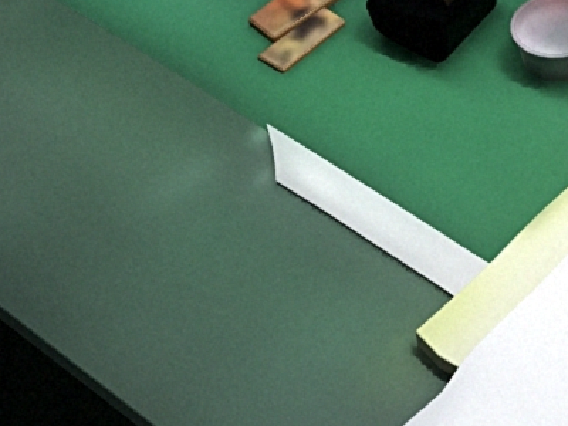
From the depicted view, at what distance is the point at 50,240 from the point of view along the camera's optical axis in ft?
5.34

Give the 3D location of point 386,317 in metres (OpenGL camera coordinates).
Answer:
(0.089, -0.090, -1.512)

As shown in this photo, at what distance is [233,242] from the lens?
159.3cm

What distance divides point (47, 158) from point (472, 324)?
46.9cm

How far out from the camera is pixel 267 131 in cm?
168.0

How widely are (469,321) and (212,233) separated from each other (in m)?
0.27

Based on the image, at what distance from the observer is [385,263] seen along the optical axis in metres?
1.55

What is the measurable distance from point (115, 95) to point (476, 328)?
47.5cm

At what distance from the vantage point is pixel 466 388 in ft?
4.60

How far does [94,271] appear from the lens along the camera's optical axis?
159.6 cm

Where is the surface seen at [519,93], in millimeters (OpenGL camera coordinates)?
(224, 115, -1663)

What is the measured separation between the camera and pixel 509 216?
1.57 m

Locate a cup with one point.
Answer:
(563,36)

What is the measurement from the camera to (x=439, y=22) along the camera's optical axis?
1661mm
